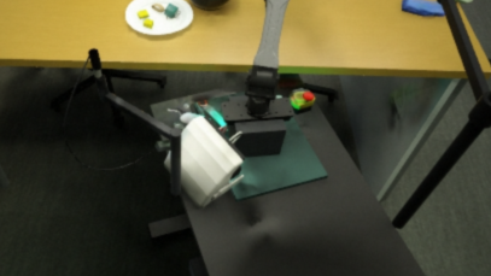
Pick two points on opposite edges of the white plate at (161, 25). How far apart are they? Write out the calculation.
Real size: about 22.6 cm
Edges: (125, 13), (192, 13)
Size in pixels = 192 - 125 = 67 px
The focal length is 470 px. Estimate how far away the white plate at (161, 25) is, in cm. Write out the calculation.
Depth = focal length * real size / size in pixels = 470 * 22.6 / 67 = 158.5 cm
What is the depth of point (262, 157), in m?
1.40
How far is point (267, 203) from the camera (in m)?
1.32
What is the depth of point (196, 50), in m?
1.50
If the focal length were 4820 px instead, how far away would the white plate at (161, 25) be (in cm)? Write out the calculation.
Depth = focal length * real size / size in pixels = 4820 * 22.6 / 67 = 1625.9 cm
